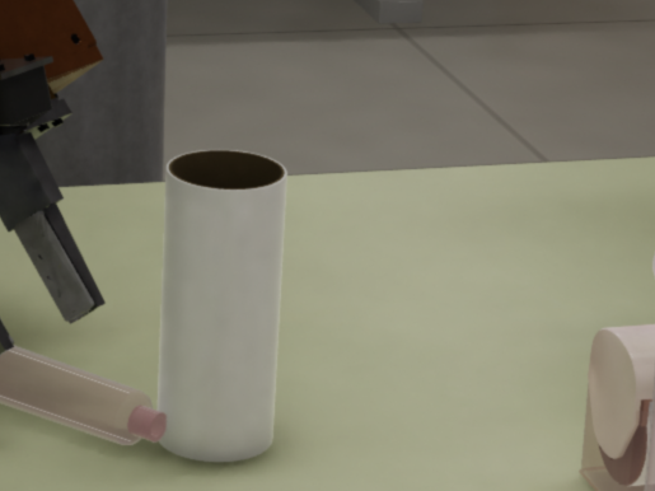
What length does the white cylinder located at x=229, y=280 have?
10.8 cm.

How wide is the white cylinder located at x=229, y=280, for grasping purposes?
4.0 cm.

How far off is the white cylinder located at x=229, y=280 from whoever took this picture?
89.9 cm.

